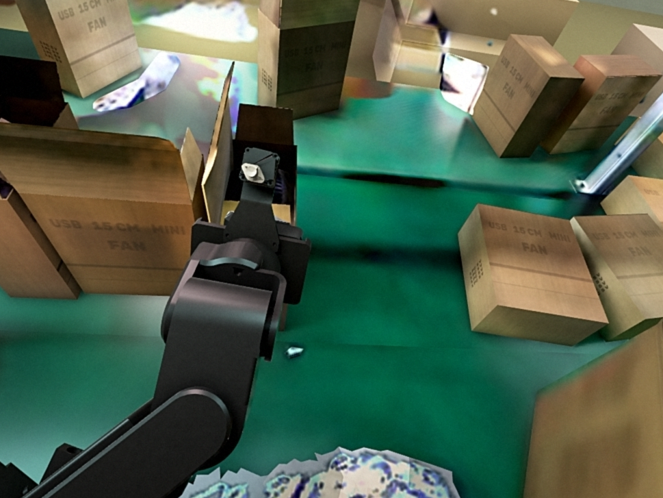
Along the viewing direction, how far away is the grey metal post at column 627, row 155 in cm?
90.5 cm
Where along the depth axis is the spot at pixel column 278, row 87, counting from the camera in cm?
89.7 cm
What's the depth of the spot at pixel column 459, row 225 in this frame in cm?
86.5 cm
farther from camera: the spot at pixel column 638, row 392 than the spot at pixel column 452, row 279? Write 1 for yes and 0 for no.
0
